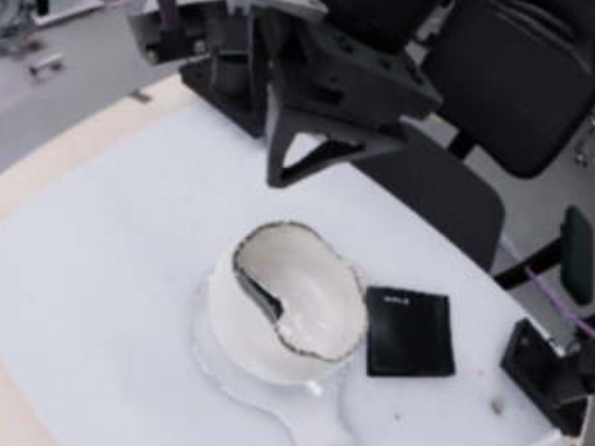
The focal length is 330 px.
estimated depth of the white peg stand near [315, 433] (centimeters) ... 25.8
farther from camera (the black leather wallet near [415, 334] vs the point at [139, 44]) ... black leather wallet near [415, 334]
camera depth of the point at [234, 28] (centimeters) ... 33.2
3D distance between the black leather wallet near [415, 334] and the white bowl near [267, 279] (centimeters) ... 17.5
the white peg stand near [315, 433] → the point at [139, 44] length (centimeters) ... 31.4
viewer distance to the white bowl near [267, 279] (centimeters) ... 32.3
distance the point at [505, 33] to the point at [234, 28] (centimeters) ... 79.9
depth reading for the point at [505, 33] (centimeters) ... 68.8
